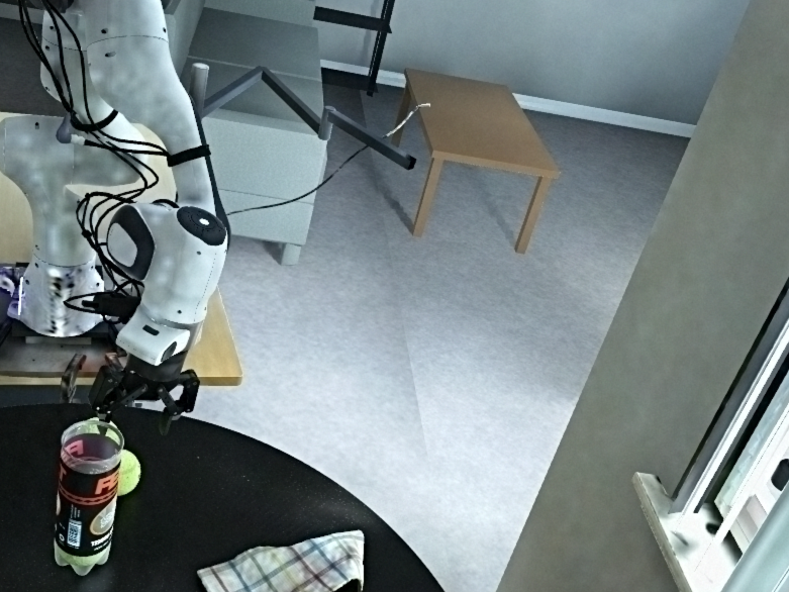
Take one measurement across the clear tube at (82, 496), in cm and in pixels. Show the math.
Actual size ≈ 7.4 cm
Endpoints: (57, 493), (115, 501)
Apparent size = sqrt((115 - 57)^2 + (501 - 493)^2) = 59 px
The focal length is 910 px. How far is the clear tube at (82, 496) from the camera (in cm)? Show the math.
Depth = focal length * actual size / apparent size = 910 * 7.4 / 59 = 114.1 cm
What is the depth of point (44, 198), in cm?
151.0
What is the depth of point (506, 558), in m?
2.448
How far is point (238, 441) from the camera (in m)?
1.507
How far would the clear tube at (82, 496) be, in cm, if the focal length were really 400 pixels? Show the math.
Depth = focal length * actual size / apparent size = 400 * 7.4 / 59 = 50.2 cm
